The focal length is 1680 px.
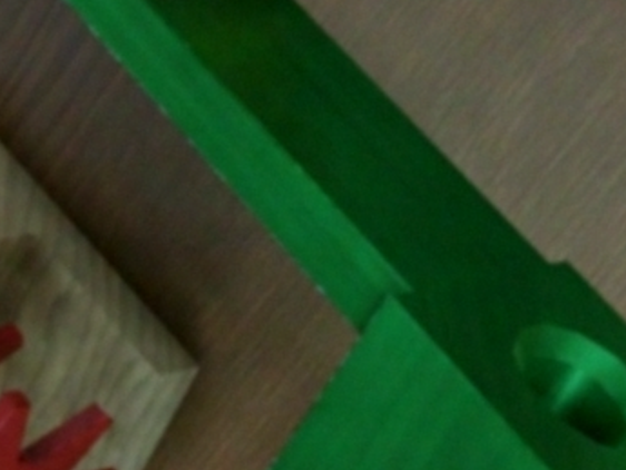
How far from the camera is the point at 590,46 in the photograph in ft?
0.930

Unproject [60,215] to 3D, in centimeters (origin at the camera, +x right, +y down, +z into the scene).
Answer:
(-5.5, -0.4, 37.1)

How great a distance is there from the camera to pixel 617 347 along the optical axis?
0.496 feet

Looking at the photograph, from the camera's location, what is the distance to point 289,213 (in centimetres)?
14.9

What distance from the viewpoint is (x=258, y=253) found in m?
0.337

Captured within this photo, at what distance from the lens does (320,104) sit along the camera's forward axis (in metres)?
0.159

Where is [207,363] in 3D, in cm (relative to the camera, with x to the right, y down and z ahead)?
(-2.2, 2.7, 34.9)

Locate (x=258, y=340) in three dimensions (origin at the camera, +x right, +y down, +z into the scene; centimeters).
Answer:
(-1.1, 2.1, 33.9)

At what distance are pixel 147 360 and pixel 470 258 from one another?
0.200 meters

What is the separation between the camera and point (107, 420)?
0.304 meters

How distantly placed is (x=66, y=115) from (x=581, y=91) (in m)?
0.131

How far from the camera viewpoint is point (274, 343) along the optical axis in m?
0.336

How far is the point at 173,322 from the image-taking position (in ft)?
1.163

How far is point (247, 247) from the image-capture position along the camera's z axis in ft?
1.112
